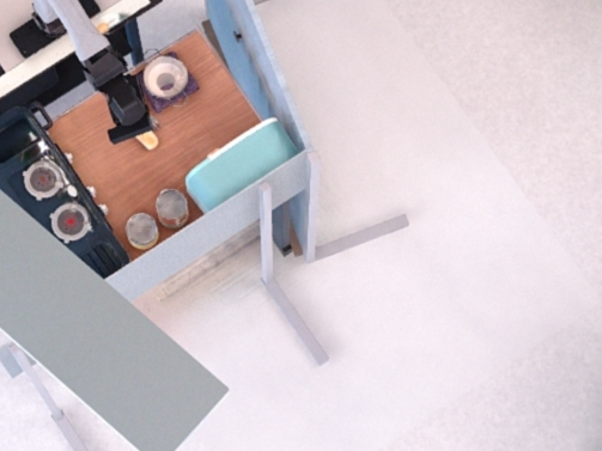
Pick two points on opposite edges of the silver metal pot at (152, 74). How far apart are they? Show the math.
True size ≈ 9.8 cm
Opposite edges: (142, 77), (187, 77)
Size in the image = 187 − 142 = 45 px
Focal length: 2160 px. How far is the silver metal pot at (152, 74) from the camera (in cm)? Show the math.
Depth = focal length × true size / size in the image = 2160 × 9.8 / 45 = 470.4 cm
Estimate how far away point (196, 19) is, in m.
5.494
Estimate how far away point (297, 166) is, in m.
4.520
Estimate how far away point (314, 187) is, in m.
4.636
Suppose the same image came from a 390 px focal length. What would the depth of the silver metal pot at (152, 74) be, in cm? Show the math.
Depth = focal length × true size / size in the image = 390 × 9.8 / 45 = 84.9 cm
